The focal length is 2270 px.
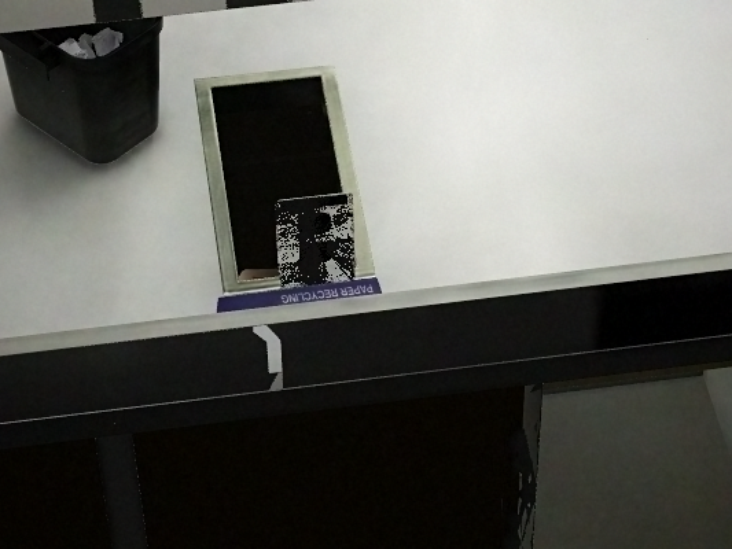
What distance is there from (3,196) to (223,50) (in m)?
0.339

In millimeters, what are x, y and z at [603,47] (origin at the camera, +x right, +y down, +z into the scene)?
(279, -267, 2674)

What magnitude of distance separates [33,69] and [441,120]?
468mm

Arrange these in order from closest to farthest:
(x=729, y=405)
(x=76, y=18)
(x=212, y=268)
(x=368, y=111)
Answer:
(x=76, y=18)
(x=212, y=268)
(x=368, y=111)
(x=729, y=405)

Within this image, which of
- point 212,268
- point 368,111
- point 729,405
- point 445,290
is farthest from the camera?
point 729,405

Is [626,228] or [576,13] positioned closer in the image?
[626,228]

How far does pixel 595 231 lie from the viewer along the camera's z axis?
8.070ft

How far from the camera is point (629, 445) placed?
10.513ft

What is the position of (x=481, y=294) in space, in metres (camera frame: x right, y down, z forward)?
(0.115, 0.020, 2.260)

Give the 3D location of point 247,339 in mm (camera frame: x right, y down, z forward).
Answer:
(-117, 65, 2248)

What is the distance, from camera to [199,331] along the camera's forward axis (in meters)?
2.231

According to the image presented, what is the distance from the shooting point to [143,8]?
195.2cm

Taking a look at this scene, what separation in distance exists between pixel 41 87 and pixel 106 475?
451mm

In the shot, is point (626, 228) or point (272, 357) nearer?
point (272, 357)

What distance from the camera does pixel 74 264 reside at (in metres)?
2.436

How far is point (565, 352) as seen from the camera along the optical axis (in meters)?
2.332

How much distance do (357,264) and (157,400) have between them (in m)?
0.279

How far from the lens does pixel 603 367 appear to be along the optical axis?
235.6cm

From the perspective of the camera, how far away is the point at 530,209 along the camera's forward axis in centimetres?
248.5

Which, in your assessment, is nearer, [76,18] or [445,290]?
[76,18]

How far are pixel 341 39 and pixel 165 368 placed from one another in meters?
0.595

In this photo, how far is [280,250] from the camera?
2166 millimetres

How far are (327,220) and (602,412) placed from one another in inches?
46.61
